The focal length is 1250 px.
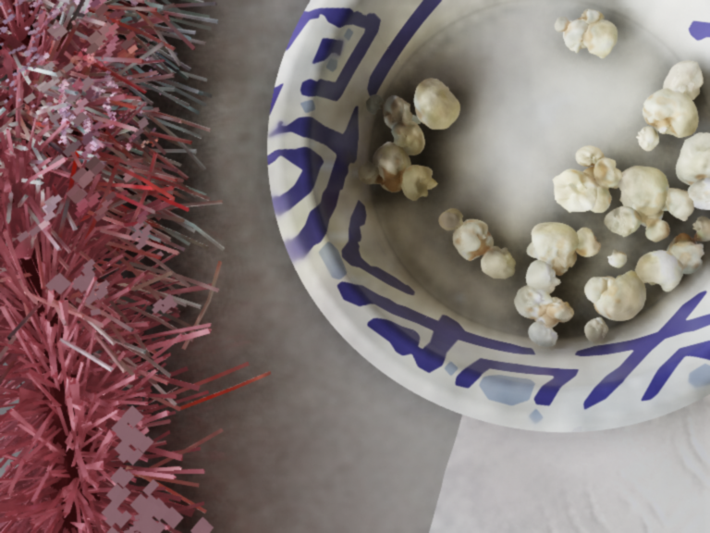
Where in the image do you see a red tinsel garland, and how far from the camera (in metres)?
(55, 489), 0.327 metres

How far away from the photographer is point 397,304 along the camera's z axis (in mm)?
333

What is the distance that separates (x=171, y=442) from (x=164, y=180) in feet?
0.247

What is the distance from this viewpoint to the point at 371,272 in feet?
1.100

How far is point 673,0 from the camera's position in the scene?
1.132 feet

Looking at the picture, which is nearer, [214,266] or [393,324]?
[393,324]

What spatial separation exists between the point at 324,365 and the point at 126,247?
0.066m

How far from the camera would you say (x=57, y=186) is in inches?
13.17

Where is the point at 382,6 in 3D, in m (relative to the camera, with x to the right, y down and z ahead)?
(0.007, -0.070, 0.339)

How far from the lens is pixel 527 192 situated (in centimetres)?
35.6

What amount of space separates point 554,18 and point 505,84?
0.024 m

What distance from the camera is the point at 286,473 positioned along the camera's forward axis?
1.166 ft

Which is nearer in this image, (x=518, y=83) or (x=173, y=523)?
(x=173, y=523)

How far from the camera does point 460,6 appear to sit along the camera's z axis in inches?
14.09

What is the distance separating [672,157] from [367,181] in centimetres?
8.7

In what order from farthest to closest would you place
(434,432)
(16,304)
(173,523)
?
(434,432), (16,304), (173,523)

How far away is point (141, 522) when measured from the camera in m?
0.305

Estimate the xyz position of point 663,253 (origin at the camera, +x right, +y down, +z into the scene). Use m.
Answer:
(0.084, -0.004, 0.341)
